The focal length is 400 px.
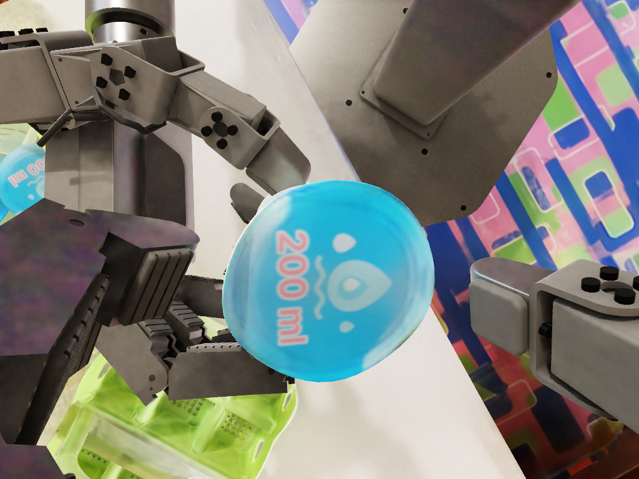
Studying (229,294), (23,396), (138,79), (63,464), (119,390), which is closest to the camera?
(23,396)

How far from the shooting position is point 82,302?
68 millimetres

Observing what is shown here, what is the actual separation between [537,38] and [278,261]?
94.7 cm

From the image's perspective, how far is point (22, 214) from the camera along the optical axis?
3.12 inches

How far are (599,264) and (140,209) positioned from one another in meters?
0.192

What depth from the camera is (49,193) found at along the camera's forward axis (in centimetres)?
18.4

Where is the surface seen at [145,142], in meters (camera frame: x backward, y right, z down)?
(-0.209, -0.090, -0.050)

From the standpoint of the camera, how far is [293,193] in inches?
4.78

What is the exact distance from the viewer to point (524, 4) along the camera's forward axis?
385 millimetres

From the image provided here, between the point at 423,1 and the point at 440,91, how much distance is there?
0.657 feet

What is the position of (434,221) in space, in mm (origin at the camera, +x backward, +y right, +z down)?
(-853, 243, -39)

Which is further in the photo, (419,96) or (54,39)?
(419,96)

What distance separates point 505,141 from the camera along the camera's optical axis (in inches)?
33.32

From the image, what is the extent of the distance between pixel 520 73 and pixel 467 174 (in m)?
0.233

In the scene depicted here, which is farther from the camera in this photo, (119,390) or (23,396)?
(119,390)

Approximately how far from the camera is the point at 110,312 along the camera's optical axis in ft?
0.317

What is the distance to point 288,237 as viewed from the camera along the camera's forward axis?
4.90 inches
